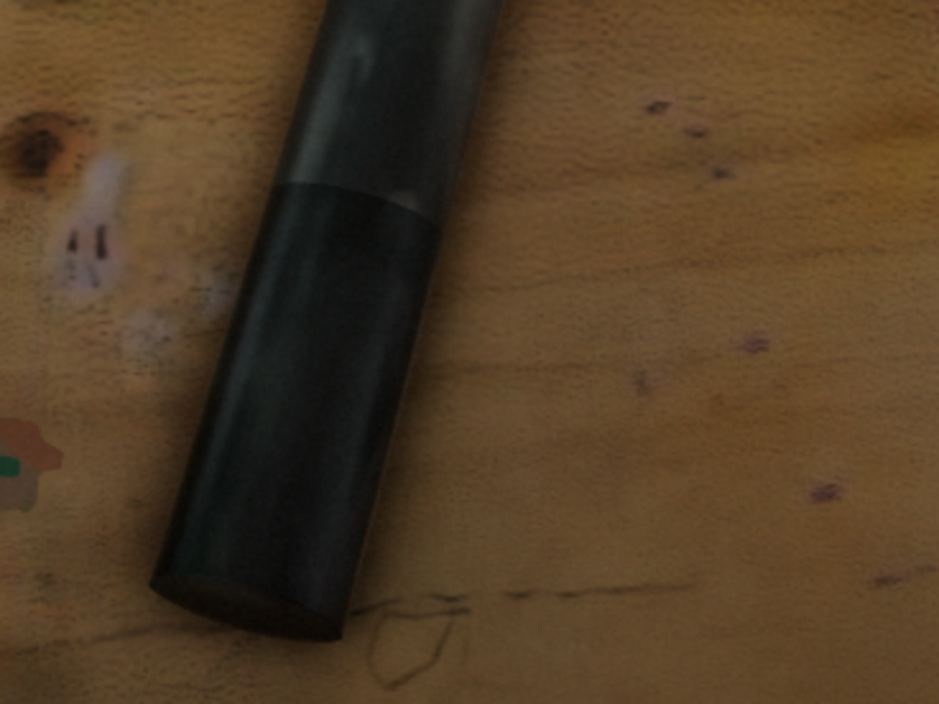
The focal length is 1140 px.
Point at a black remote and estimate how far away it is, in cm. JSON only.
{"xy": [404, 3], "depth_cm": 23.4}
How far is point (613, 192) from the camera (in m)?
0.242
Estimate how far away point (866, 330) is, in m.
0.235
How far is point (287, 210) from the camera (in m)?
0.226
